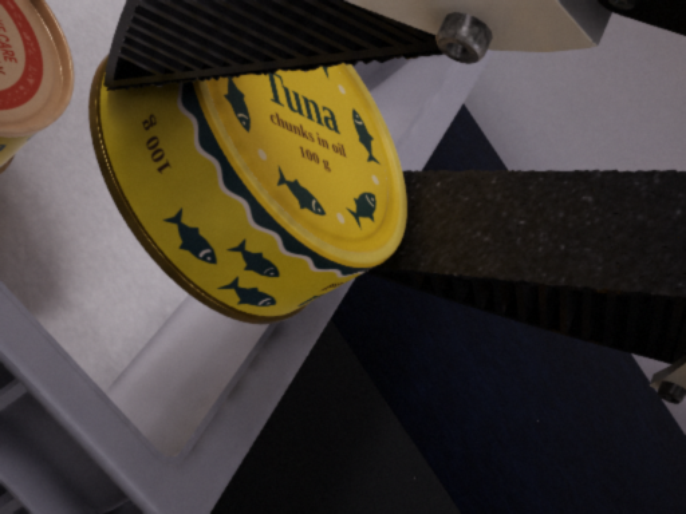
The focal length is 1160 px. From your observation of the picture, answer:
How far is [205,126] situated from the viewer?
0.23 metres

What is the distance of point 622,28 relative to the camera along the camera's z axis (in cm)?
72.2

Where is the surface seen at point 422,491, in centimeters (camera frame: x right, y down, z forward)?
(3.3, 9.8, 48.6)

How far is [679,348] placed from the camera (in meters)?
0.24

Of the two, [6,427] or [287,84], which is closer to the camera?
[6,427]

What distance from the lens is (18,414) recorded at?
0.765ft

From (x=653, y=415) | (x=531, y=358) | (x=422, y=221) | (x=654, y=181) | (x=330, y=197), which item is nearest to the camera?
(x=654, y=181)

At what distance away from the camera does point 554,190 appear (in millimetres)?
247

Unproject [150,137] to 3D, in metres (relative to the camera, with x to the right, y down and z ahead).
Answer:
(-0.039, -0.024, 0.233)

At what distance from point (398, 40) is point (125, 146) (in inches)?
3.38

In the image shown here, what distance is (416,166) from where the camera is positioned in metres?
0.37

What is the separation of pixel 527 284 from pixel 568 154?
0.54m

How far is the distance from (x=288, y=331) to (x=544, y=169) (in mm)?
518

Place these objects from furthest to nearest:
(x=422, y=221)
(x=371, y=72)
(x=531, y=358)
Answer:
(x=531, y=358) → (x=371, y=72) → (x=422, y=221)

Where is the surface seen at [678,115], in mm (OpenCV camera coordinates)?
(209, -88, 723)

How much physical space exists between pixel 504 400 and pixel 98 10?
0.27 meters

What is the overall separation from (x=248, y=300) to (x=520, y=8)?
12.1 centimetres

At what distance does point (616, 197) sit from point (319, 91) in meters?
0.07

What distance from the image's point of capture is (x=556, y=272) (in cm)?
23.4

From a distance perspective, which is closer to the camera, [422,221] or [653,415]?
[422,221]

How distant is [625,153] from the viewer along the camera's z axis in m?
0.74

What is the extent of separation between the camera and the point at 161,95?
0.763 feet

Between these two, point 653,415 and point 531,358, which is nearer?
point 531,358
